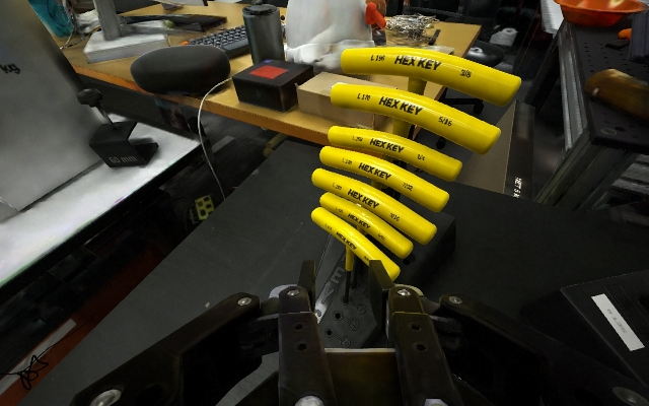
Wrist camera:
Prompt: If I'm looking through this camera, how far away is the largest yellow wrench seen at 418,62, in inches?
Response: about 7.6 inches

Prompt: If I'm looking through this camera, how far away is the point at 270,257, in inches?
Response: about 13.1 inches

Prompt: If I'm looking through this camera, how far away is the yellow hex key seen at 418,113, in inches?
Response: about 7.5 inches

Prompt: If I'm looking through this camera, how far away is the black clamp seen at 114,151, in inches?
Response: about 22.6 inches

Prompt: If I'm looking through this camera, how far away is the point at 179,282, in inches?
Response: about 12.4 inches

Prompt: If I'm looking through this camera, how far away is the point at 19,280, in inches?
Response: about 17.1 inches

